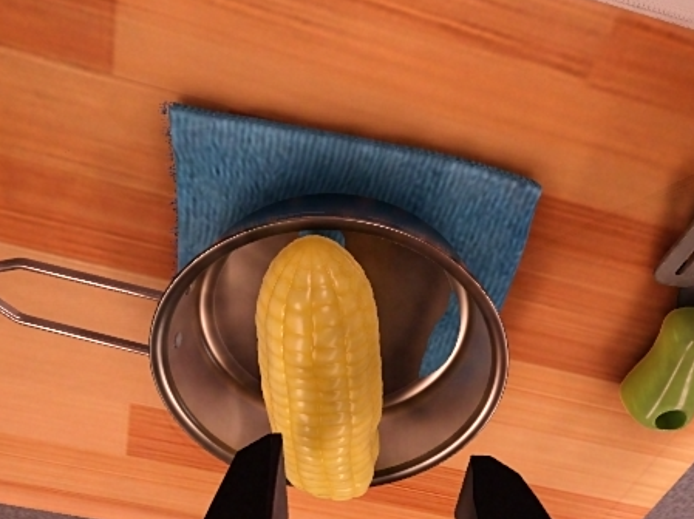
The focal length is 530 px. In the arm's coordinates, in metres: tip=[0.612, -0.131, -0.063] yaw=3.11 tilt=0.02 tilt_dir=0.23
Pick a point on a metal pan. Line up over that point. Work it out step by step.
Metal pan: pixel (435, 417)
Going straight down, the gripper lands at: (373, 410)
Error right in the image ≈ 0.022 m
Error up in the image ≈ -0.025 m
Image right, in the arm's axes = (cos(yaw), sin(yaw)) = (cos(3.11), sin(3.11)) = (-1.000, 0.032)
Image up, in the arm's axes = (-sin(yaw), cos(yaw)) = (-0.032, -1.000)
Move = error right × image right + error up × image up = 0.022 × (-1.000, 0.032) + (-0.025) × (-0.032, -1.000) = (-0.021, 0.026) m
Target = tip + move = (0.612, -0.131) + (-0.021, 0.026) = (0.591, -0.105) m
Distance to move = √((-0.021)² + 0.026²) = 0.033 m
Lined up already (within 0.02 m)? 0.033 ≥ 0.02, so no
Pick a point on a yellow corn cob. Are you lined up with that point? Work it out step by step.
Yellow corn cob: pixel (312, 291)
Going straight down, the gripper lands at: (373, 410)
Error right in the image ≈ -0.014 m
Error up in the image ≈ 0.042 m
Image right, in the arm's axes = (cos(yaw), sin(yaw)) = (cos(3.11), sin(3.11)) = (-1.000, 0.032)
Image up, in the arm's axes = (-sin(yaw), cos(yaw)) = (-0.032, -1.000)
Move = error right × image right + error up × image up = -0.014 × (-1.000, 0.032) + 0.042 × (-0.032, -1.000) = (0.013, -0.042) m
Target = tip + move = (0.612, -0.131) + (0.013, -0.042) = (0.625, -0.173) m
Distance to move = √(0.013² + (-0.042)²) = 0.044 m
Lined up (within 0.02 m)? 0.044 ≥ 0.02, so no
